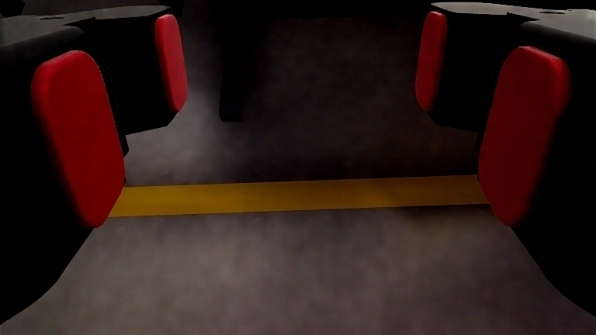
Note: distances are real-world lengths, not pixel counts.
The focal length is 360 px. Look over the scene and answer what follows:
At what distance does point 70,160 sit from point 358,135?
805 mm

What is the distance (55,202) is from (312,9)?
84.3 cm

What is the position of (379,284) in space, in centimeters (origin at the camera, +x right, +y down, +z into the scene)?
(16.4, 23.4, 73.1)

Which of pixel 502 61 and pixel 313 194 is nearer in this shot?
pixel 502 61

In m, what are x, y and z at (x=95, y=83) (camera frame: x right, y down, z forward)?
(-0.044, -0.018, 0.079)

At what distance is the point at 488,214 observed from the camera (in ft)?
2.551

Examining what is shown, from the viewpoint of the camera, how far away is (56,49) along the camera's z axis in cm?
6.9

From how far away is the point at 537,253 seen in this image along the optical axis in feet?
0.220

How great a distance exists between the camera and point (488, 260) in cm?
74.4

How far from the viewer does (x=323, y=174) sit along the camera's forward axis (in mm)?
815

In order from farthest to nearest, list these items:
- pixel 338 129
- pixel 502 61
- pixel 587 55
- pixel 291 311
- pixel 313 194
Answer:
pixel 338 129, pixel 313 194, pixel 291 311, pixel 502 61, pixel 587 55

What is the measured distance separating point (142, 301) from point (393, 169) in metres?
0.593

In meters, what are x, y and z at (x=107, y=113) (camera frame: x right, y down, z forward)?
(-0.044, -0.013, 0.085)

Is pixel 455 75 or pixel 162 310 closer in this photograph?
pixel 455 75

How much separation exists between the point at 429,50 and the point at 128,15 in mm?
105

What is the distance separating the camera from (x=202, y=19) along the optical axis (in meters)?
0.974

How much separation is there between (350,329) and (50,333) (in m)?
0.583

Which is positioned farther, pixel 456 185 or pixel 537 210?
pixel 456 185

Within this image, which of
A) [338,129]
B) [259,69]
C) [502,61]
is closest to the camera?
[502,61]

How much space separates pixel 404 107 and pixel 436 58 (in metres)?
0.782

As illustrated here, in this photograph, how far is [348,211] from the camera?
785mm

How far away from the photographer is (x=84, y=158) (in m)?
0.072

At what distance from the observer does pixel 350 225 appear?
0.774m
